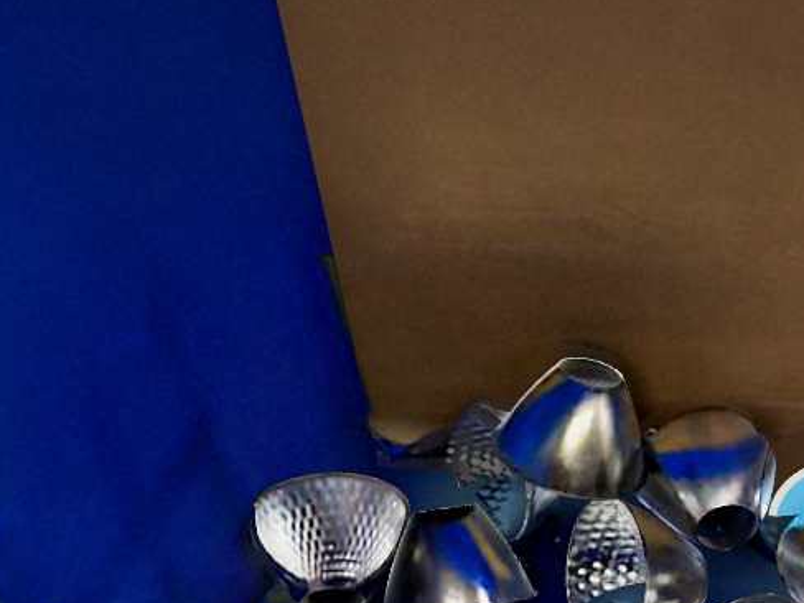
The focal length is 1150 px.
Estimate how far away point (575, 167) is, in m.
0.508
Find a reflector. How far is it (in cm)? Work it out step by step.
Position in the image: (719, 463)
Edges: (644, 433), (766, 510)
Apparent size = sqrt((766 - 644)^2 + (510 - 433)^2) = 144 px
Physical size ≈ 6.7 cm
Depth = focal length * physical size / apparent size = 1150 * 6.7 / 144 = 53.5 cm
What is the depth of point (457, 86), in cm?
50.3
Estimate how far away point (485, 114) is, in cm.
50.6
